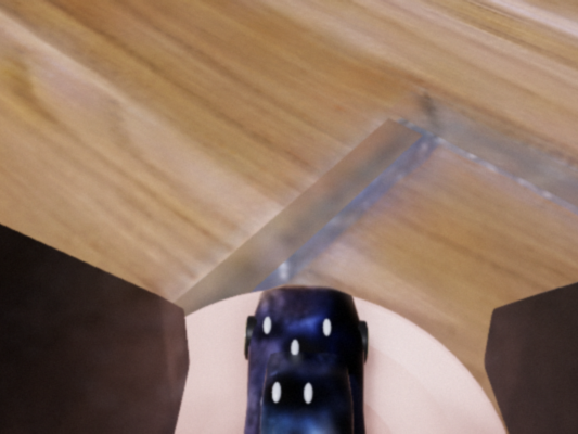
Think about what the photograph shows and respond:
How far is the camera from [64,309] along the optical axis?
0.056 meters

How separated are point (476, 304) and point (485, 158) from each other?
0.211ft

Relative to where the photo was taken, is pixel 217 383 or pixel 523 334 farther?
pixel 217 383

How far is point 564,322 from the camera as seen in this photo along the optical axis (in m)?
0.076

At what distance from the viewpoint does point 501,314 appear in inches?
3.87

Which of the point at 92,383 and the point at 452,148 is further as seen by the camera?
the point at 452,148

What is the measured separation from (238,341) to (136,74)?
13.2 centimetres

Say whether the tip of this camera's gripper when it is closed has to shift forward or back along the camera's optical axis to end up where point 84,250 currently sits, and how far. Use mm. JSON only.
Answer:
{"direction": "forward", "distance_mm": 88}

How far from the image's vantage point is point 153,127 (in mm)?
234

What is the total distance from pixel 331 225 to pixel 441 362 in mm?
60

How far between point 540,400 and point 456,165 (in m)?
0.150

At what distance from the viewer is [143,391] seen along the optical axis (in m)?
0.080

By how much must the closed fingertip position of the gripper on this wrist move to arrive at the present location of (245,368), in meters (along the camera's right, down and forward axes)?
(-0.019, 0.019, 0.059)

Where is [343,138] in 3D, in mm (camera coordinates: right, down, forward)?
(19, -28, 233)

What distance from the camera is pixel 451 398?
157 mm

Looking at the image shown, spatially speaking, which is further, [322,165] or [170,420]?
[322,165]

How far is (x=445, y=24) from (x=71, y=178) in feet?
0.575

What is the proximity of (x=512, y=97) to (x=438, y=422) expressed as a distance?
0.147 meters

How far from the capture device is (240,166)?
8.71 inches

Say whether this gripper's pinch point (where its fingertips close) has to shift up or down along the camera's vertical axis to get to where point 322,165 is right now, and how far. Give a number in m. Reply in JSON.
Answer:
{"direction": "up", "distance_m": 0.037}

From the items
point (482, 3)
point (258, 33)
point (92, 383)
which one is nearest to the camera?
point (92, 383)

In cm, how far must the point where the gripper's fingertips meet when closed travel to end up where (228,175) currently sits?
12.0

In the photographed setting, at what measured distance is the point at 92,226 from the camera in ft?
0.659

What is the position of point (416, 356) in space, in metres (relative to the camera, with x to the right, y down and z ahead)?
(0.032, 0.035, 0.164)

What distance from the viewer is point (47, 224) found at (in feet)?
0.659

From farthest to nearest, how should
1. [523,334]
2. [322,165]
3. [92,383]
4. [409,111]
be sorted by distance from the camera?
[409,111], [322,165], [523,334], [92,383]

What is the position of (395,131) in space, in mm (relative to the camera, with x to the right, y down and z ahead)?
(39, -31, 237)
